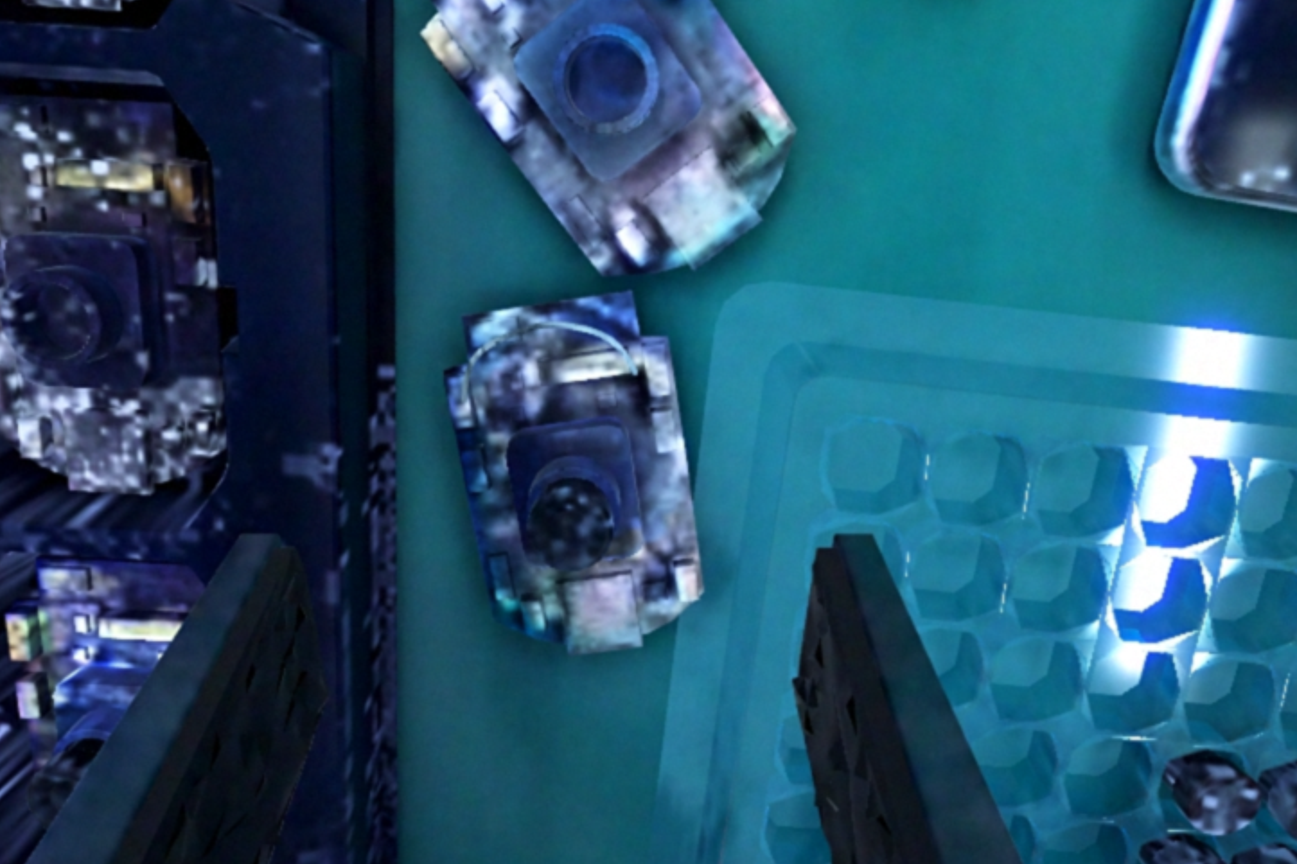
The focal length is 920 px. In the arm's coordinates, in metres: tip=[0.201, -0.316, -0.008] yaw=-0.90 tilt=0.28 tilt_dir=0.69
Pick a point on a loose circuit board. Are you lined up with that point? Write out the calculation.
Loose circuit board: at (532, 379)
Spot straight below the gripper: (584, 456)
Offset right in the picture: about -0.010 m
Offset up in the picture: about 0.012 m
Picture right, in the arm's axes = (cos(yaw), sin(yaw)) = (cos(-0.90), sin(-0.90)) = (0.622, -0.783)
Picture up, in the arm's axes = (-sin(yaw), cos(yaw)) = (0.783, 0.622)
Move = offset right * picture right + offset up * picture up = -0.010 * (0.622, -0.783) + 0.012 * (0.783, 0.622) = (0.003, 0.015) m
Target = tip + move = (0.201, -0.316) + (0.003, 0.015) = (0.204, -0.301) m
Distance to move = sqrt(0.003^2 + 0.015^2) = 0.015 m
Lined up (within 0.02 m)? 0.015 < 0.02, so yes
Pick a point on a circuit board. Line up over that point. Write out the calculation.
Circuit board: at (56, 318)
Spot straight below the gripper: (584, 456)
Offset right in the picture: about -0.086 m
Offset up in the picture: about 0.024 m
Picture right, in the arm's axes = (cos(yaw), sin(yaw)) = (cos(-0.90), sin(-0.90)) = (0.622, -0.783)
Picture up, in the arm's axes = (-sin(yaw), cos(yaw)) = (0.783, 0.622)
Move = offset right * picture right + offset up * picture up = -0.086 * (0.622, -0.783) + 0.024 * (0.783, 0.622) = (-0.035, 0.082) m
Target = tip + move = (0.201, -0.316) + (-0.035, 0.082) = (0.166, -0.234) m
Distance to move = sqrt((-0.035)^2 + 0.082^2) = 0.089 m
Already lined up (within 0.02 m)? 0.089 >= 0.02, so no
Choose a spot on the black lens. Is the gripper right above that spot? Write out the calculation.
Black lens: at (1213, 798)
Spot straight below the gripper: (584, 456)
Offset right in the picture: about 0.116 m
Offset up in the picture: about -0.066 m
Picture right, in the arm's axes = (cos(yaw), sin(yaw)) = (cos(-0.90), sin(-0.90)) = (0.622, -0.783)
Picture up, in the arm's axes = (-sin(yaw), cos(yaw)) = (0.783, 0.622)
Move = offset right * picture right + offset up * picture up = 0.116 * (0.622, -0.783) + (-0.066) * (0.783, 0.622) = (0.020, -0.132) m
Target = tip + move = (0.201, -0.316) + (0.020, -0.132) = (0.221, -0.448) m
Distance to move = sqrt(0.020^2 + (-0.132)^2) = 0.134 m
Lined up (within 0.02 m)? 0.134 >= 0.02, so no
